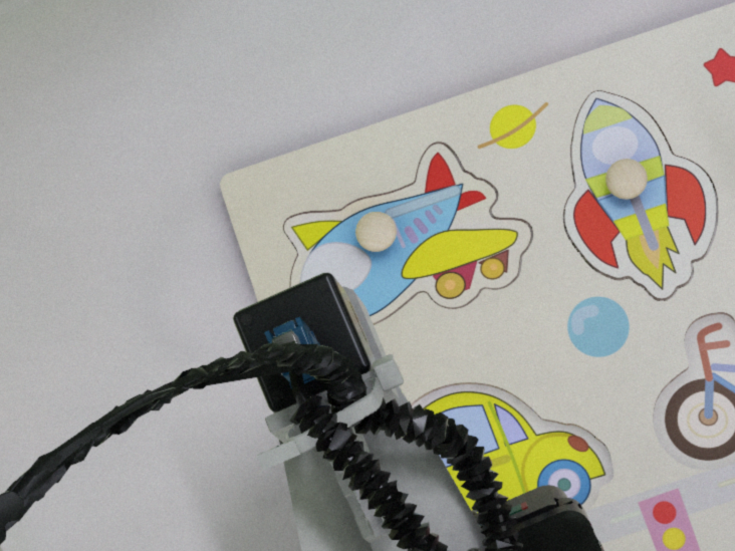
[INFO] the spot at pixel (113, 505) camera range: 0.81 m.
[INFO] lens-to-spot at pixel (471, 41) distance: 0.83 m.
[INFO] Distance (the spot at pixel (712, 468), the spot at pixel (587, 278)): 0.07 m.
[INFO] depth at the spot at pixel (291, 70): 0.83 m.
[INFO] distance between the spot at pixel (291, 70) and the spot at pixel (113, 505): 0.15 m.
